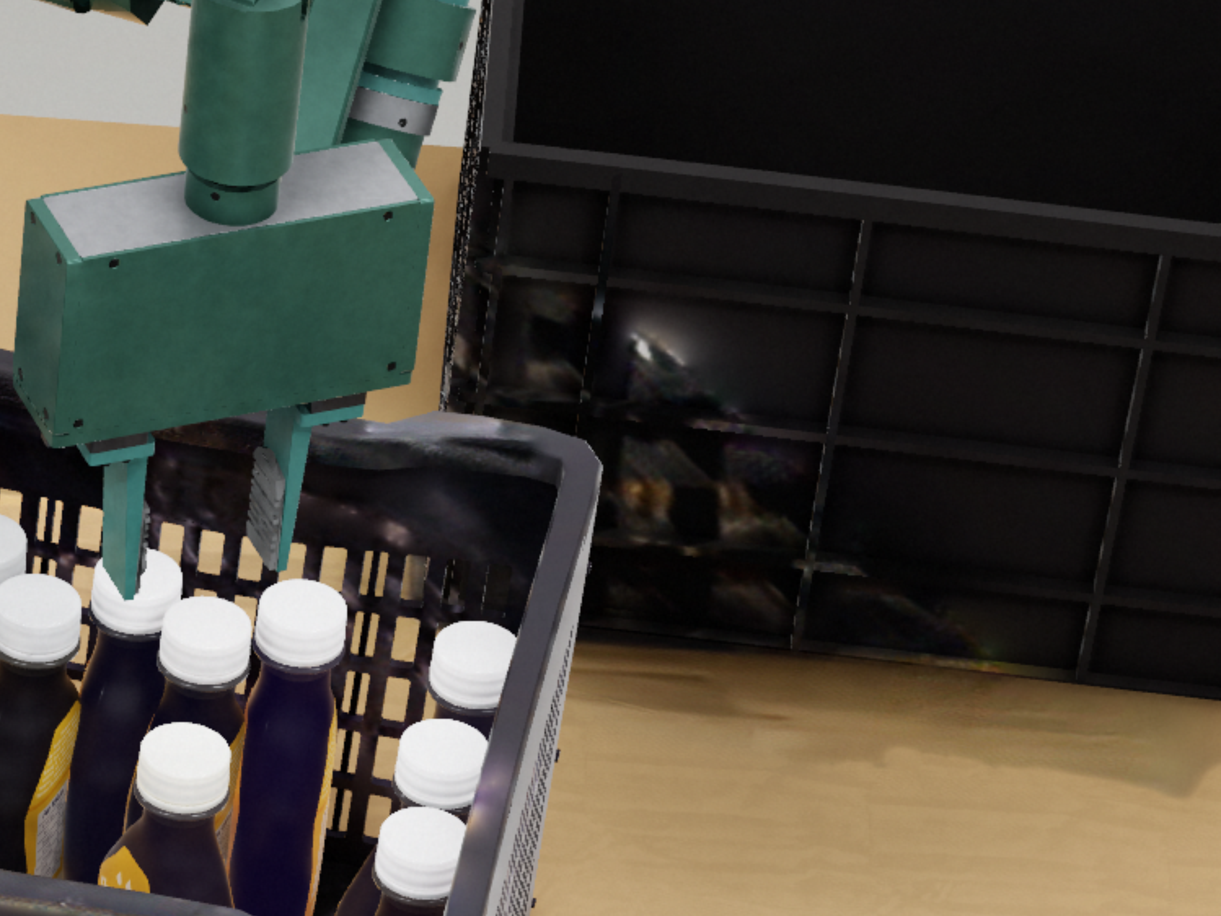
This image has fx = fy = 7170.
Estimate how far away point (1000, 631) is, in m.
3.240
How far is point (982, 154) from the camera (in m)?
3.472
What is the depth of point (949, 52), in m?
3.437
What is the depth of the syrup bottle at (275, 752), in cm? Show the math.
Actual span ≈ 3.9 cm
Endpoints: (243, 749), (333, 759)
Span in the image = √((333 - 243)² + (759 - 749)²) = 91 px
Distance from the camera = focal length · actual span / span in the image = 7170 · 3.9 / 91 = 307.3 cm
